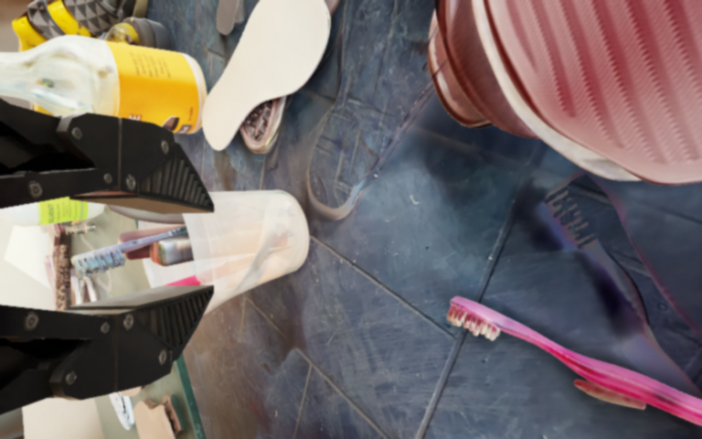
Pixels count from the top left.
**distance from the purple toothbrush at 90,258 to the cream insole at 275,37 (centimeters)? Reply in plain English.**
The distance is about 23.3 centimeters.

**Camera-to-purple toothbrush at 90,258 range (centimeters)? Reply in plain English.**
Around 28.0 centimeters.

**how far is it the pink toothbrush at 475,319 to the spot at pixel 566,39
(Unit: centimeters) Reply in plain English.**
I get 16.5 centimeters.

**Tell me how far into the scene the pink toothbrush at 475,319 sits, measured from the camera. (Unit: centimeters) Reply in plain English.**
It's about 25.2 centimeters away.

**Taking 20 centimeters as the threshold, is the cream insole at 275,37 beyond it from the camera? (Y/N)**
Y

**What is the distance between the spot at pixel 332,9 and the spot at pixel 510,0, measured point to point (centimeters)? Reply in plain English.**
I get 18.0 centimeters.

